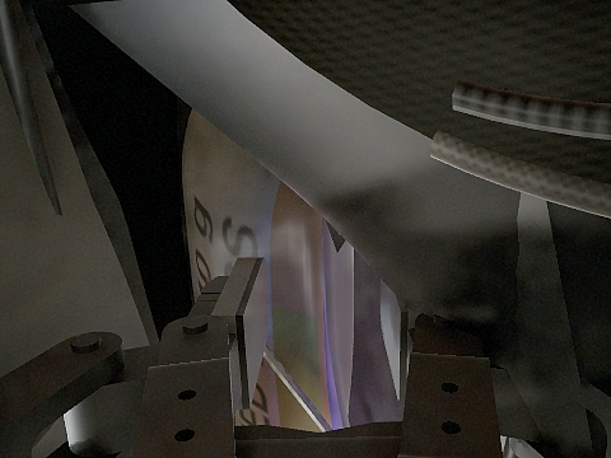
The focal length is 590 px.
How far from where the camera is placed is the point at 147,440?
0.241 feet

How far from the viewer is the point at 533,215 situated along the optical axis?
81 mm

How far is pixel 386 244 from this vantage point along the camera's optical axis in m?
0.109

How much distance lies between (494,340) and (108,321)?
0.099 m

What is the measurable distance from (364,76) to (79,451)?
0.083 metres

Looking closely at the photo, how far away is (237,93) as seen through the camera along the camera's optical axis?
0.110m

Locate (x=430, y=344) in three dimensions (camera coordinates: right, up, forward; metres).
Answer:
(0.022, -0.020, 0.103)

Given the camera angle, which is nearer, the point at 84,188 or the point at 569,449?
the point at 569,449

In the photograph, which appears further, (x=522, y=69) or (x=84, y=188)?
(x=84, y=188)

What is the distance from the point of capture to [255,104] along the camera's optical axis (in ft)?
0.358

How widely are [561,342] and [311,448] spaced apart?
0.042 metres

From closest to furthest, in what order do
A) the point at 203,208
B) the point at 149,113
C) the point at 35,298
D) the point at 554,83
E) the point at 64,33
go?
the point at 554,83, the point at 35,298, the point at 203,208, the point at 64,33, the point at 149,113

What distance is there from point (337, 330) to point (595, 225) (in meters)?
0.143

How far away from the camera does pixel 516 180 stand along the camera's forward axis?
70mm

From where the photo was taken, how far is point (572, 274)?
0.270ft

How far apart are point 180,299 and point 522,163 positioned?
333 mm

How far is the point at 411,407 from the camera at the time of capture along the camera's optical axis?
77mm

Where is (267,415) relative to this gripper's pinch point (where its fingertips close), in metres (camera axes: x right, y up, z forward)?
(-0.019, -0.050, 0.066)

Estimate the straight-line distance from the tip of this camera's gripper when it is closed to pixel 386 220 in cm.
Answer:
5.1

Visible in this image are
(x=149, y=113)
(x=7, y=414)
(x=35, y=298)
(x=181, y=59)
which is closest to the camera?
(x=7, y=414)

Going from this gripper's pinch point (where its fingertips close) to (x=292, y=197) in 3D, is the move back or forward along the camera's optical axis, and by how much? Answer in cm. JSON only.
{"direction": "forward", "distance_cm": 2.7}

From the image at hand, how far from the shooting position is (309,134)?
10.4 cm

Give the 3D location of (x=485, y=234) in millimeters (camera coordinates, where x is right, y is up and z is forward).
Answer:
(28, -1, 90)

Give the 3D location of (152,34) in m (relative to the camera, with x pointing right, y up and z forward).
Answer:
(-0.029, 0.037, 0.114)

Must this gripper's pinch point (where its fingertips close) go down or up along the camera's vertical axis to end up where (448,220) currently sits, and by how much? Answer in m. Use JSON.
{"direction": "up", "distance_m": 0.019}

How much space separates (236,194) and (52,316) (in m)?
0.069

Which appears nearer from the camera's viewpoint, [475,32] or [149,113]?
[475,32]
